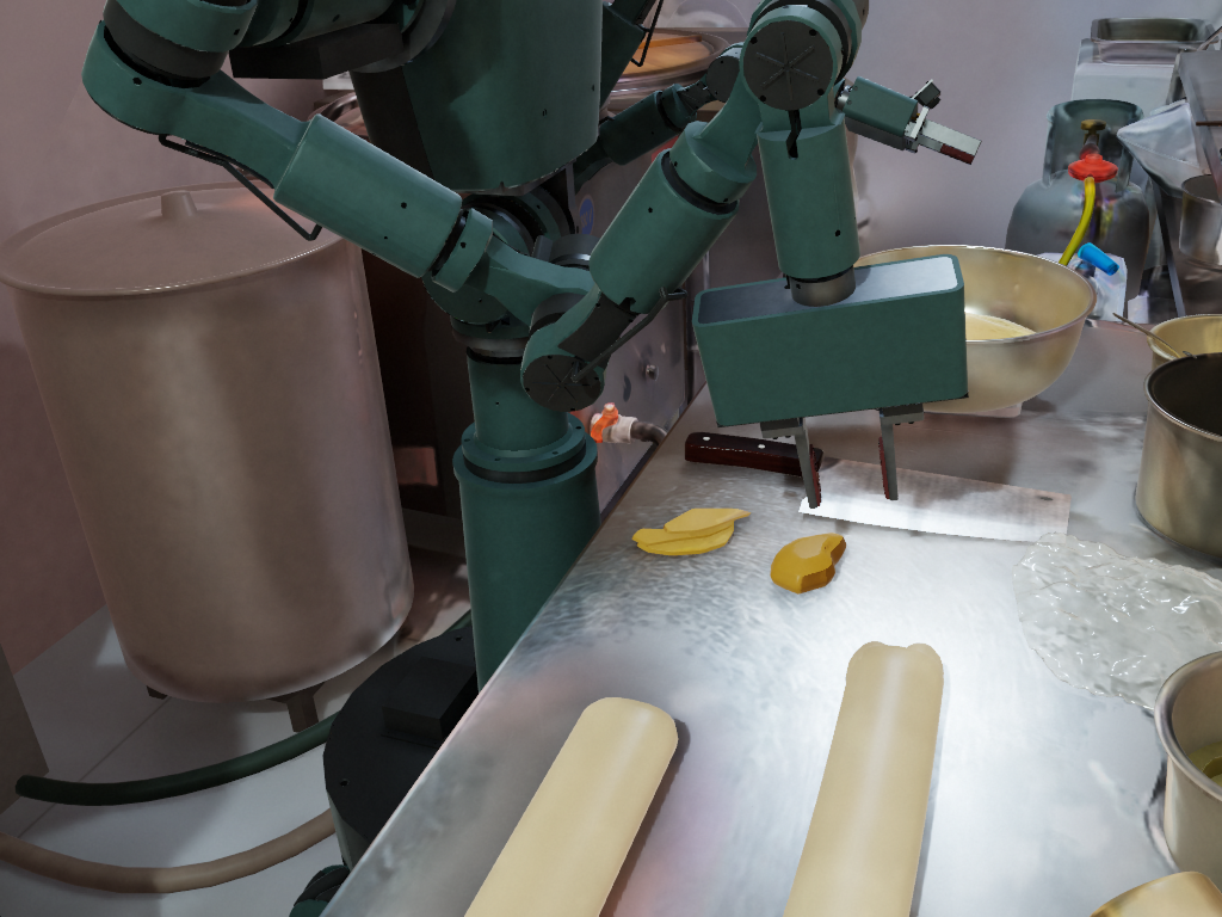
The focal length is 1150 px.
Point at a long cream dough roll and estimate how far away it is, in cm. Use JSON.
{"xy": [877, 738], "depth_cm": 60.0}
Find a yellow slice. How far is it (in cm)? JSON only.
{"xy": [699, 523], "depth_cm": 84.3}
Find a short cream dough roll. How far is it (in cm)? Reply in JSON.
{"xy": [623, 773], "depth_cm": 59.3}
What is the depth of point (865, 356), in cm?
66.9
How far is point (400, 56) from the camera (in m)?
0.880
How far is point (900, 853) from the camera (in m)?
0.538
